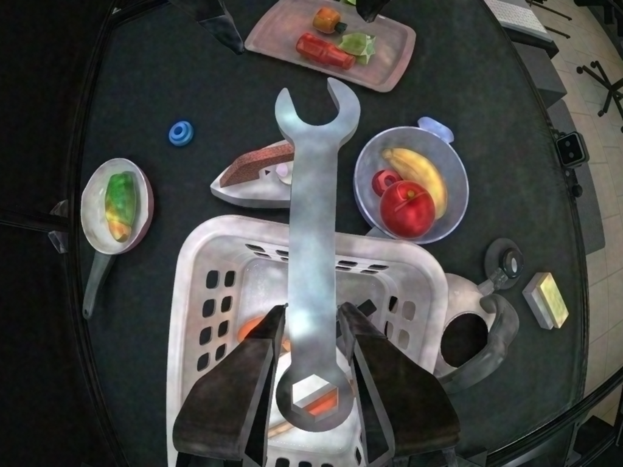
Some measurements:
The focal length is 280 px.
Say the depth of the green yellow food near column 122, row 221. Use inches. The camera is 11.0 inches from the green yellow food near column 122, row 221.
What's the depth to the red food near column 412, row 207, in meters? I'd estimate 0.241 meters.
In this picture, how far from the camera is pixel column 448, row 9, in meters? Its depth is about 0.345 meters.
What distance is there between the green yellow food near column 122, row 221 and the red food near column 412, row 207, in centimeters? roughly 31.3 centimeters
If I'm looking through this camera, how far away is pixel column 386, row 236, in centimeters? It's 24.8 centimeters away.
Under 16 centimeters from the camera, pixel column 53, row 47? no
